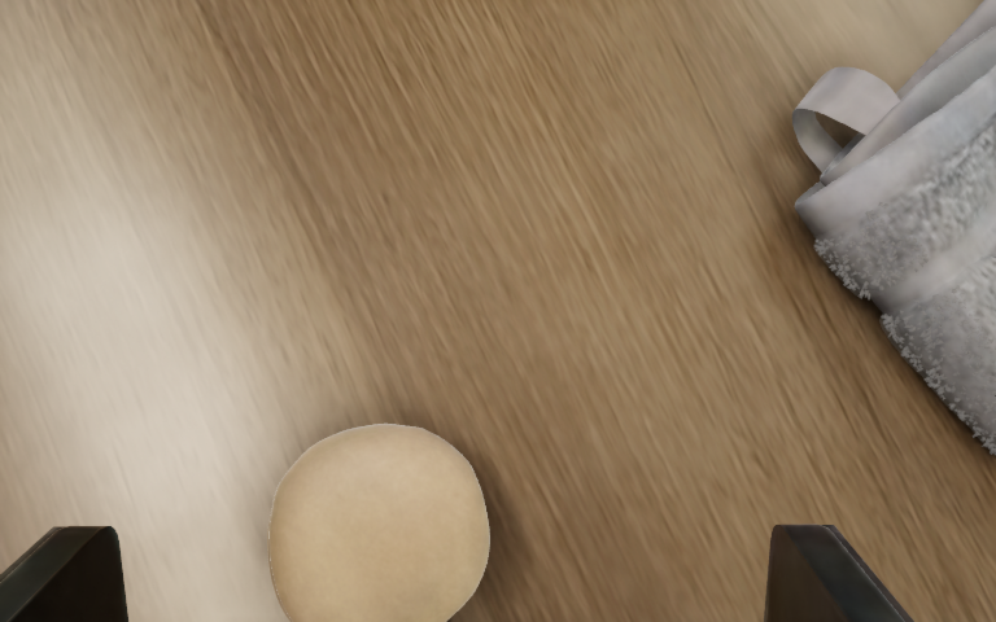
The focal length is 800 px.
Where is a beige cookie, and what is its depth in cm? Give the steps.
Position in the image: (413, 535)
Edge pixels: (268, 522), (488, 522)
Span in pixels = 488 − 268 = 220 px
Actual span ≈ 5.1 cm
Depth = focal length × actual span / span in pixels = 800 × 5.1 / 220 = 18.5 cm
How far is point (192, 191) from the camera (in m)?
0.22
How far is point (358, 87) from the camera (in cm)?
23.2
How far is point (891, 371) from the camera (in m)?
0.22
